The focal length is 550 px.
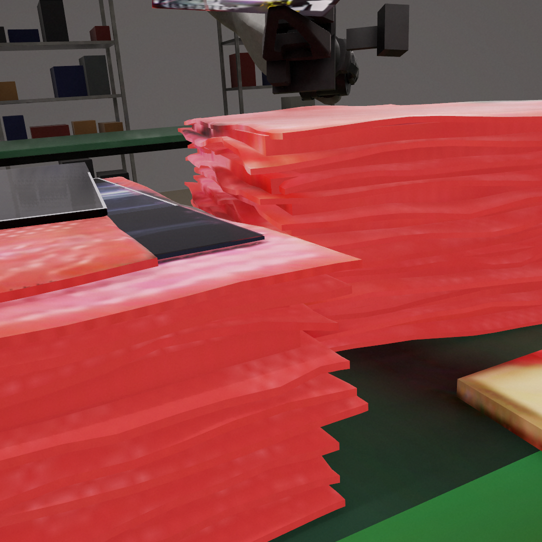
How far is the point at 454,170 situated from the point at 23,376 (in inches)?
8.51

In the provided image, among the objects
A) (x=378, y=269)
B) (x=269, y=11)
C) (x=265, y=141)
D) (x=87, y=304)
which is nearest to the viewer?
(x=87, y=304)

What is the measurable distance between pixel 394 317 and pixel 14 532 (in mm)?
199

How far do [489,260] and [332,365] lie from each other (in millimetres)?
166

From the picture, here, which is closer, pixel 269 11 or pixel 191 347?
pixel 191 347

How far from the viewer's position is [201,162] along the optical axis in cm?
42.0

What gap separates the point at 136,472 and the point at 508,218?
229 millimetres

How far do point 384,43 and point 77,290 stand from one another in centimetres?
46.0

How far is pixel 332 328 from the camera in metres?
0.181

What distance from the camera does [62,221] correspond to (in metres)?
0.237

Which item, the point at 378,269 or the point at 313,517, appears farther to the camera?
the point at 378,269

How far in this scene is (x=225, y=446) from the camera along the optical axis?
0.167 m

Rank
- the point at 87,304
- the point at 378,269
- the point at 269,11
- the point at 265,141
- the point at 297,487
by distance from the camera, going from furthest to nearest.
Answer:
the point at 269,11
the point at 378,269
the point at 265,141
the point at 297,487
the point at 87,304

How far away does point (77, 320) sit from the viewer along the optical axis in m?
0.144

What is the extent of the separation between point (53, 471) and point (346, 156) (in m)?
0.179

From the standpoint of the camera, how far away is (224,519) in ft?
0.588

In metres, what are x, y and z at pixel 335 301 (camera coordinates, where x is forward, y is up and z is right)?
(0.274, -0.015, 0.032)

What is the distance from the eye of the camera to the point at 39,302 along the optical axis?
0.520 ft

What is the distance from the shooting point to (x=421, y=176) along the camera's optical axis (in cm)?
28.7

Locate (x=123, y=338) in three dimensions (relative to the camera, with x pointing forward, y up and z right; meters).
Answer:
(0.151, -0.018, -0.040)

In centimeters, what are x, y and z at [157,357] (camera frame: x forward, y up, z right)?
(16.3, -2.6, -3.4)

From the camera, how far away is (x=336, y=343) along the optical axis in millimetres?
294

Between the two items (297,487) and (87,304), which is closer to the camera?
(87,304)
